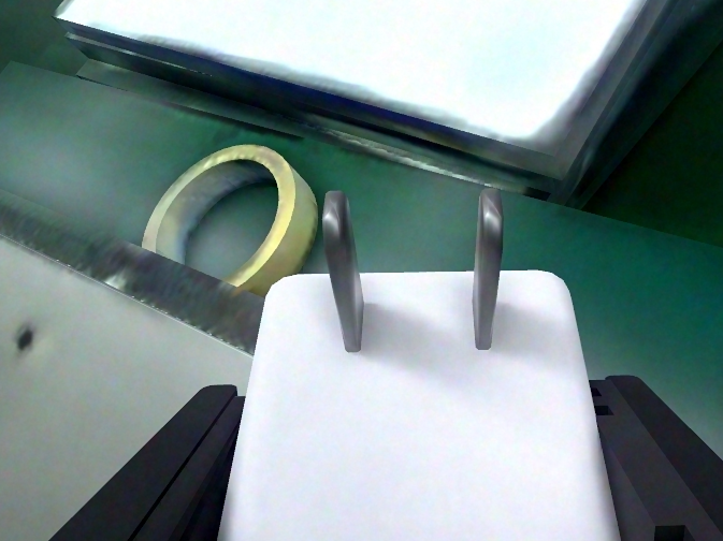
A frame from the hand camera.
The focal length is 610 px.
(1) With depth held fixed, what translation aligns the gripper with the cream tape roll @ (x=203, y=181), in cm? No need to be exact. Spell it out.
Solution: Left thirteen centimetres and up zero centimetres.
(2) After going 13 centimetres forward, am I still short of the cream tape roll? (Y/N)
Solution: Y.
